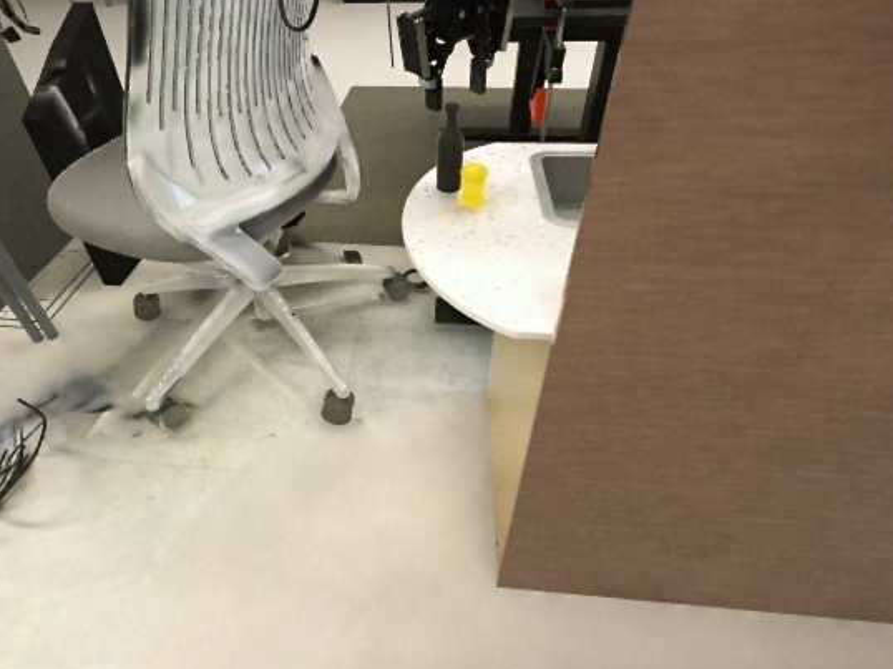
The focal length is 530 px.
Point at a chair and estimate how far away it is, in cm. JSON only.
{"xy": [196, 40], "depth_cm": 67.9}
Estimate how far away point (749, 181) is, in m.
0.360
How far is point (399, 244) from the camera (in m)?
1.539
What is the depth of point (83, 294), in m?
1.427
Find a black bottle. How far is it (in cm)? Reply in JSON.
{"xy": [448, 175], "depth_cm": 65.0}
